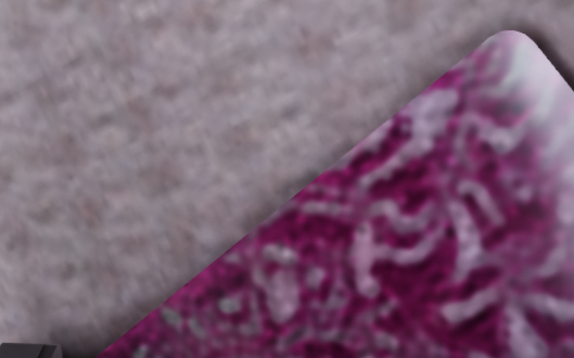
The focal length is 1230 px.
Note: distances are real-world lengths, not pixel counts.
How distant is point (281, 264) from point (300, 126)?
0.051 ft

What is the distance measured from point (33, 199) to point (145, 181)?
0.054 ft

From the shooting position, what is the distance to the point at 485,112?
12.5cm

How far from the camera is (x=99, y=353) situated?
155 millimetres

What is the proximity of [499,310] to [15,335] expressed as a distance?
0.065 meters

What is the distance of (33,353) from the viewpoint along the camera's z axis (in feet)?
0.474

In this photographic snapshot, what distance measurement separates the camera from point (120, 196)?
0.149 meters

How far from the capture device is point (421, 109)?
12.8cm

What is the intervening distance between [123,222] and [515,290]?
49 mm

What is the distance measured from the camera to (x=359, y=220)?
13.3 cm

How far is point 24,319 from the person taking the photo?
158 mm

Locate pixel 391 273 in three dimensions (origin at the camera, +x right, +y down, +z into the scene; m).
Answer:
(0.011, 0.010, 0.133)

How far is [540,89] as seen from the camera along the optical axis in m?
0.123

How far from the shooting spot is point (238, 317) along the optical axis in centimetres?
14.1

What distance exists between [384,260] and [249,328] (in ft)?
0.062

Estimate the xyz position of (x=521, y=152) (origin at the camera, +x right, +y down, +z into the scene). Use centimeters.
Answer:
(2.4, -0.3, 12.5)

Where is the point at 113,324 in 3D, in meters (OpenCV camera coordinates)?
(-0.022, 0.018, 0.153)
